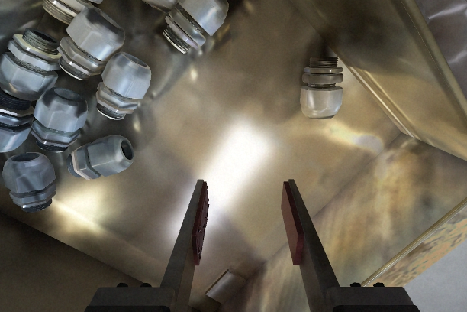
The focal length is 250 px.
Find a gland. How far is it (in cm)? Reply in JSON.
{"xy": [320, 69], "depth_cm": 18.0}
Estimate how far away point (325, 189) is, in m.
0.251
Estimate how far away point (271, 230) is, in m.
0.264
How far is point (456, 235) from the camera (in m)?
0.290
